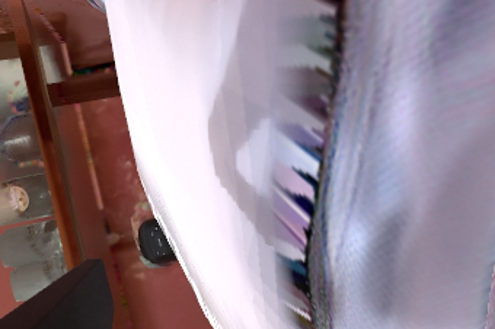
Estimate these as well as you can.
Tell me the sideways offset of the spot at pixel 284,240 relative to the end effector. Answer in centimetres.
left by 0.3 centimeters

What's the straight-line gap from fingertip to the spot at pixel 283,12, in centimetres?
5.1 centimeters

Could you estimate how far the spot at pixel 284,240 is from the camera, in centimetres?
12.5 centimeters

